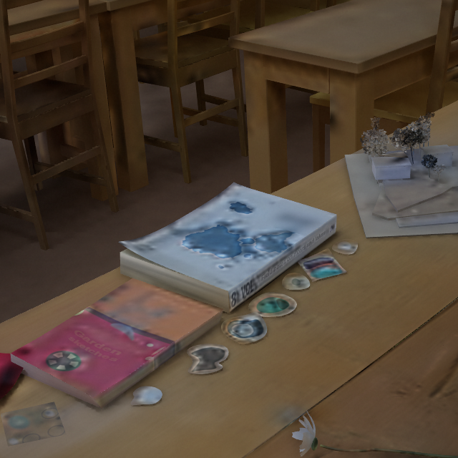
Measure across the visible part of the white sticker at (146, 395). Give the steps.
Physical span ~ 3.4 cm
Edges: (134, 395), (162, 395)
Span in pixels = 162 - 134 = 28 px
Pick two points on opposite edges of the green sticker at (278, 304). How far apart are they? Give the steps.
Physical span ~ 6.5 cm
Edges: (249, 304), (296, 304)
Span in pixels = 296 - 249 = 47 px
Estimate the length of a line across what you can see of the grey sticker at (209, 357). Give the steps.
Physical span ~ 4.3 cm
Edges: (191, 359), (226, 357)
Span in pixels = sqrt((226 - 191)**2 + (359 - 357)**2) = 35 px
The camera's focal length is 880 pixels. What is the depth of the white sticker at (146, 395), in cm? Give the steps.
Distance from the camera = focal length * physical span / span in pixels = 880 * 3.4 / 28 = 106.9 cm
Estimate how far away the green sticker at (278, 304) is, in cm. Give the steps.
Distance from the camera = focal length * physical span / span in pixels = 880 * 6.5 / 47 = 121.7 cm
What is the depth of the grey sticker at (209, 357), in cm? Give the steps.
Distance from the camera = focal length * physical span / span in pixels = 880 * 4.3 / 35 = 108.1 cm
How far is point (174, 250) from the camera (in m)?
1.294
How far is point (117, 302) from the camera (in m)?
1.199
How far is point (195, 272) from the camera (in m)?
1.233
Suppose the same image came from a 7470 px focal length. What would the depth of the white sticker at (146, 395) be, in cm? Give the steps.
Distance from the camera = focal length * physical span / span in pixels = 7470 * 3.4 / 28 = 907.1 cm
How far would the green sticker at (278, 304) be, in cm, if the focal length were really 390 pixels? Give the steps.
Distance from the camera = focal length * physical span / span in pixels = 390 * 6.5 / 47 = 53.9 cm
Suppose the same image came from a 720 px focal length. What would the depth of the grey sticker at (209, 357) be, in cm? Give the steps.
Distance from the camera = focal length * physical span / span in pixels = 720 * 4.3 / 35 = 88.5 cm
